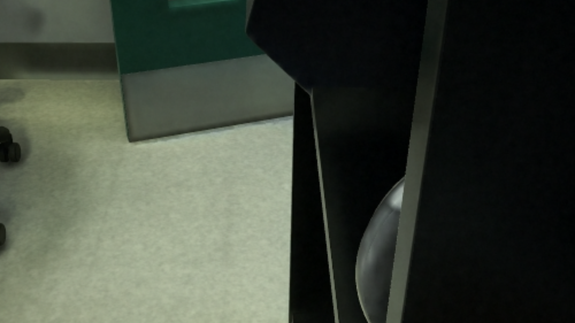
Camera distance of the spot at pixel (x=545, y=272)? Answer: 28.4 centimetres
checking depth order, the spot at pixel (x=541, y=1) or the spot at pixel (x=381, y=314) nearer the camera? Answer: the spot at pixel (x=541, y=1)
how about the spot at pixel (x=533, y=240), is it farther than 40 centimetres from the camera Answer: no
